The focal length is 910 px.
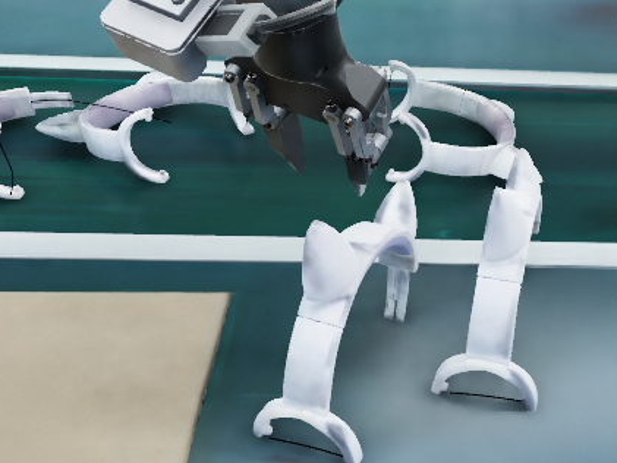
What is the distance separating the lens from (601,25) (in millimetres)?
1215

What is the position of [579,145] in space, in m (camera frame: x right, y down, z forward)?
(0.289, -0.091, 0.937)

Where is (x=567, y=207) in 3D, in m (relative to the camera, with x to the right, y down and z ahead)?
(0.245, -0.022, 0.835)

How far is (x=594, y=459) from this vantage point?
56.9cm

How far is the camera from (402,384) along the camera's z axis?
63.5 cm

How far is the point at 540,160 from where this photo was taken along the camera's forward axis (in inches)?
35.89

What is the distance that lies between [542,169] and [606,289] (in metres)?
0.21

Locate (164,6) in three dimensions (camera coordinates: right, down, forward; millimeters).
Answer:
(-57, -92, 382)

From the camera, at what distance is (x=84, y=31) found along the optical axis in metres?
1.19

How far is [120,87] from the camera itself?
1.07 meters

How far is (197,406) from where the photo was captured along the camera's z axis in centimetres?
62.4

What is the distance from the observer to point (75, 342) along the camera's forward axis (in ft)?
2.24

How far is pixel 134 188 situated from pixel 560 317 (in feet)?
1.37

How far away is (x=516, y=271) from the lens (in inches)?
23.03
